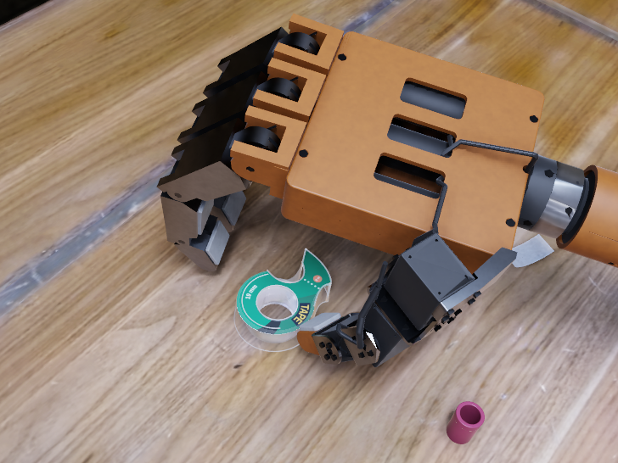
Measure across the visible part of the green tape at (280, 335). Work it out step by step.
Real size ~ 8.4 cm
Edges: (250, 345), (312, 252)
Apparent size = sqrt((312 - 250)**2 + (345 - 252)**2) = 112 px
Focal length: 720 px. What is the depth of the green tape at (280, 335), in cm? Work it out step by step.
Depth = focal length * real size / apparent size = 720 * 8.4 / 112 = 54.0 cm
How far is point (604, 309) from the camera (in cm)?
54.8
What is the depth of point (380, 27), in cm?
75.1
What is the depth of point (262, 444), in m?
0.465
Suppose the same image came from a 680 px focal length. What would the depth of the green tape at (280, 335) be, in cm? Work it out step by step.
Depth = focal length * real size / apparent size = 680 * 8.4 / 112 = 51.0 cm
